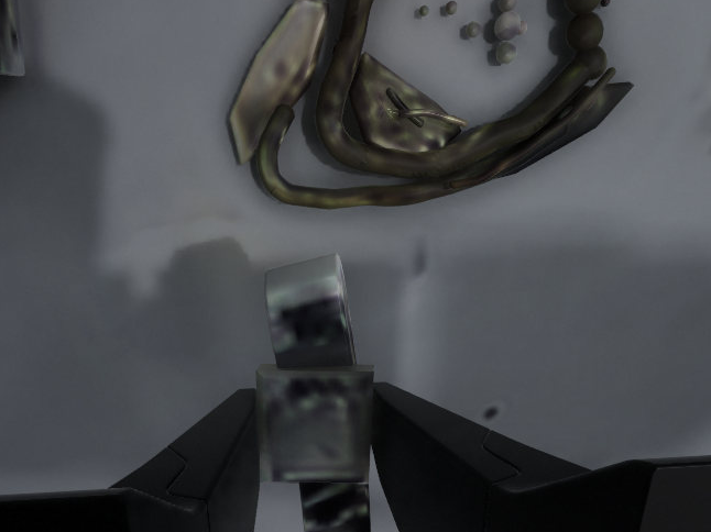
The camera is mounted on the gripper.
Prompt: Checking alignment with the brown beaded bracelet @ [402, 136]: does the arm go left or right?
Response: From the hand's current position, the brown beaded bracelet is to the right.

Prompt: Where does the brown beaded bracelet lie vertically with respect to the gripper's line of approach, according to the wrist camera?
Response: In the wrist view, the vertical jog that puts the tool tip in line with the brown beaded bracelet is 6 centimeters up.

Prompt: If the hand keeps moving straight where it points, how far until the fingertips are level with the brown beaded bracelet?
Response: The forward offset of the brown beaded bracelet from the gripper's fingertips along the tool axis is 4 centimeters.

